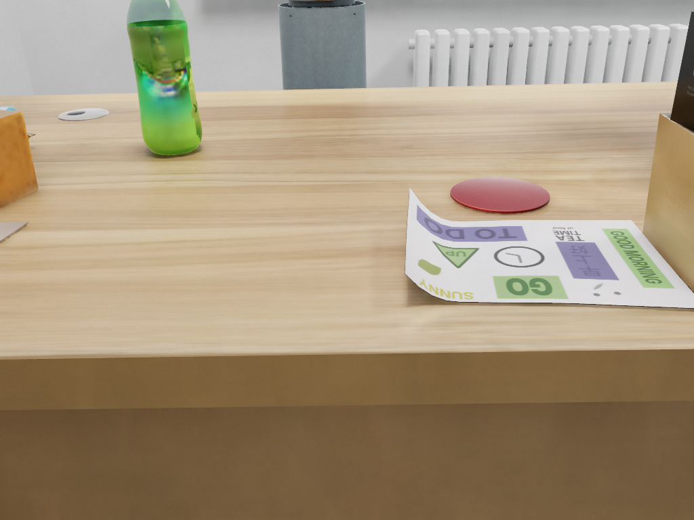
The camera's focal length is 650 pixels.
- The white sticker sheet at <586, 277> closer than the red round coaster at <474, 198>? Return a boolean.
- True
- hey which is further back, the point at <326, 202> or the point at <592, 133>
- The point at <592, 133>
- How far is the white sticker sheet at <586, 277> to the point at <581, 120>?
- 45.0 centimeters
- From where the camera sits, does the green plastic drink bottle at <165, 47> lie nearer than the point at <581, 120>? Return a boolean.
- True
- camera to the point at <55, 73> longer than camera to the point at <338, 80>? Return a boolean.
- True
